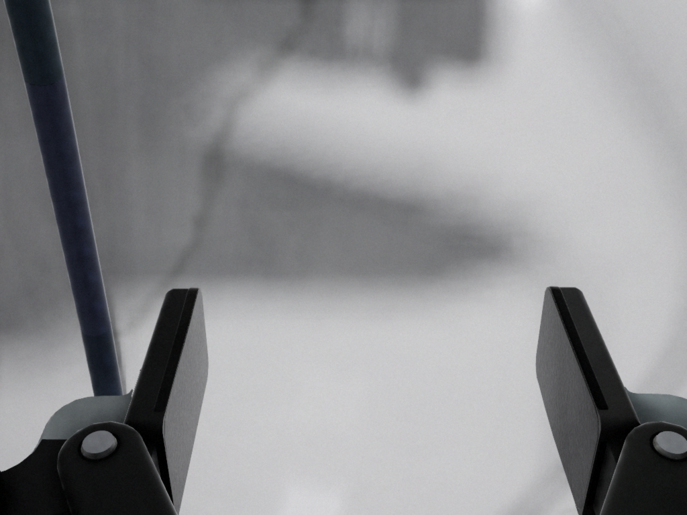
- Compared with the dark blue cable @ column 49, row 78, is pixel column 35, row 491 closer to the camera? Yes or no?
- yes
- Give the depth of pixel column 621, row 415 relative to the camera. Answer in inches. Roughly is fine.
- 5 in
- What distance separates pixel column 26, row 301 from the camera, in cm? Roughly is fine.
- 27 cm
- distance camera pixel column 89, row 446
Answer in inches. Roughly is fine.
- 4 in
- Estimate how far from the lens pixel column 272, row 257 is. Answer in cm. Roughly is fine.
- 26 cm
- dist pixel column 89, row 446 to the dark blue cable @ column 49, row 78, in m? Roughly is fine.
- 0.09 m
